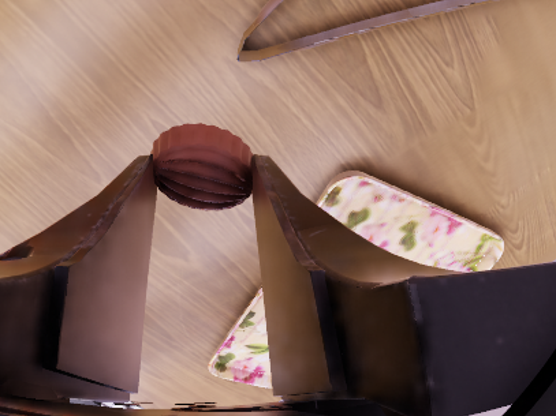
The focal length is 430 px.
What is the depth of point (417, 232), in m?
0.36
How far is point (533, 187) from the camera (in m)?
0.34
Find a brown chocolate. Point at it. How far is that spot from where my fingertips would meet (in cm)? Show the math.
Where the fingertips would meet: at (202, 153), depth ≈ 14.1 cm
Brown chocolate: at (189, 150), depth ≈ 13.6 cm
Ahead = object depth - fingertip depth = 13.6 - 14.1 = -0.5 cm
Right of the fingertips ≈ -0.4 cm
Down from the fingertips ≈ -0.1 cm
Straight-line distance = √(ahead² + right² + down²) = √((-0.5)² + (-0.4)² + (-0.1)²) = 0.6 cm
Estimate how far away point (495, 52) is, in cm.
27.9
